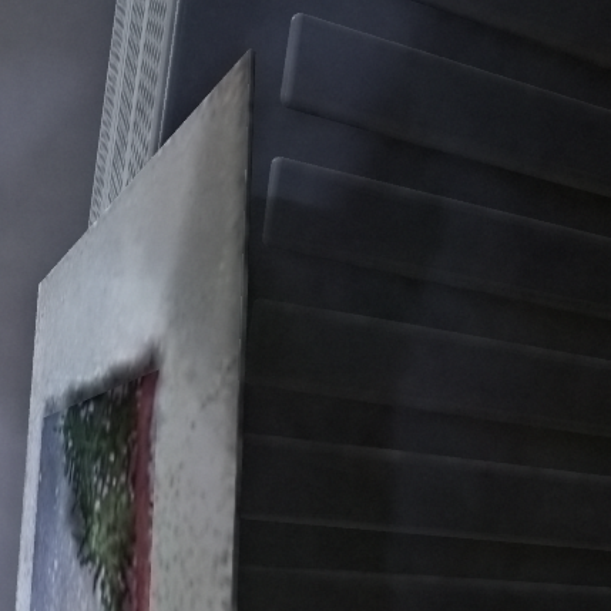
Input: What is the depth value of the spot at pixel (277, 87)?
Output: 161 mm
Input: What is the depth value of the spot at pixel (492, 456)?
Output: 183 mm
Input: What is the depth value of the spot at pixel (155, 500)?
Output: 108 mm
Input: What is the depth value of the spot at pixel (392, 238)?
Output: 171 mm
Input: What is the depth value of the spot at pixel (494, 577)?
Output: 180 mm
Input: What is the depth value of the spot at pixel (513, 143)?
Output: 190 mm
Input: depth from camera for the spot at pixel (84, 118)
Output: 258 mm
